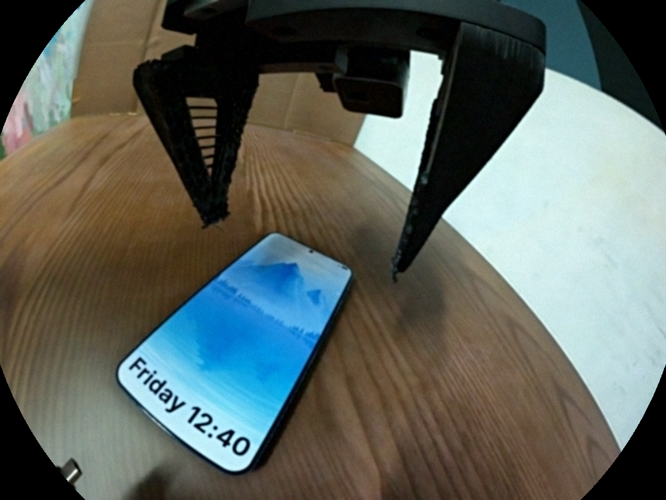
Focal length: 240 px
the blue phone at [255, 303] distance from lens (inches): 5
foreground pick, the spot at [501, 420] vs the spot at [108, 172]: spot at [501, 420]
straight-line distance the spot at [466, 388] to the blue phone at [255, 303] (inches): 6
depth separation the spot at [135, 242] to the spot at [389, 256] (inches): 4
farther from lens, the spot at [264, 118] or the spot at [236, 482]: spot at [264, 118]
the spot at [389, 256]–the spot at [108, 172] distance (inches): 13
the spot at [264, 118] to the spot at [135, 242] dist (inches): 20
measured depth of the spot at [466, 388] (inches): 5
